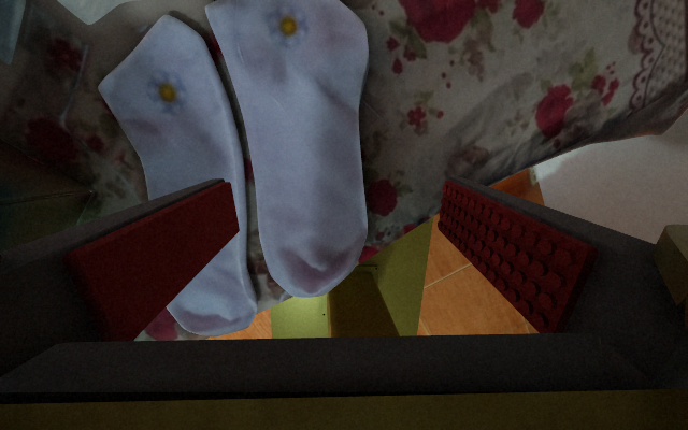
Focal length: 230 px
> Who is nearer to the camera, the spot at (32, 176) or the spot at (298, 341)?
The spot at (298, 341)
> Who is nearer to the camera, the white daisy sock at pixel (291, 67) or the spot at (314, 328)?
The white daisy sock at pixel (291, 67)
> Who is nearer to the camera, the spot at (321, 278) or the spot at (320, 2)?
The spot at (320, 2)
> What's the camera depth reading for the spot at (296, 69)? No need to be exact.
About 17 centimetres
> Guess how far the spot at (184, 111) is from the lens. No need to be exact.
About 17 centimetres
> Distance of the white daisy sock at pixel (291, 67) relative to the spot at (184, 111)? No need to be exact.
About 9 centimetres
